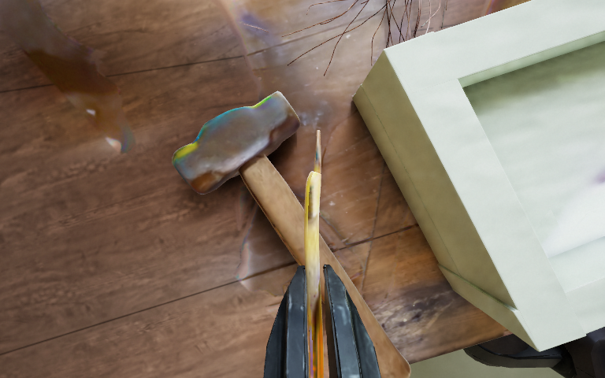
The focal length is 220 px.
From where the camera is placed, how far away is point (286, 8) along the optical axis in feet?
0.645

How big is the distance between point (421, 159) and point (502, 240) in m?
0.064

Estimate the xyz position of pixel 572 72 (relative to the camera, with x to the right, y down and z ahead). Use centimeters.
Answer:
(18.7, -8.1, 15.4)

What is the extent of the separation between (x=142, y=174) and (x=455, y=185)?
245mm

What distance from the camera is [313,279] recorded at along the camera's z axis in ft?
0.373

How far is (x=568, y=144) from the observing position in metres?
0.156

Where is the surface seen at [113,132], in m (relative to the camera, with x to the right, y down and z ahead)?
(-0.170, -0.051, 0.201)

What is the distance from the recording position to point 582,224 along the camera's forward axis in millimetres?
159

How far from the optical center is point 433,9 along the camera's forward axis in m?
0.197

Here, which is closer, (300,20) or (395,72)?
(395,72)

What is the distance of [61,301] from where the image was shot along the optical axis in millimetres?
207

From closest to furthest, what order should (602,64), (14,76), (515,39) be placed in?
(515,39), (602,64), (14,76)

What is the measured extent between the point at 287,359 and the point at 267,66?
209 millimetres

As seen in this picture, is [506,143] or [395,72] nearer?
[395,72]

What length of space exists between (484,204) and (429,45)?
9.5cm

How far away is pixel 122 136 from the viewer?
0.659ft

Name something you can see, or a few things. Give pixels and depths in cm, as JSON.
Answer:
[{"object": "pencil", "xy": [312, 225], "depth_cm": 11.3}, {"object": "sledge hammer", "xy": [246, 146], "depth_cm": 16.3}]

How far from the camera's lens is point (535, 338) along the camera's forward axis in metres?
0.132
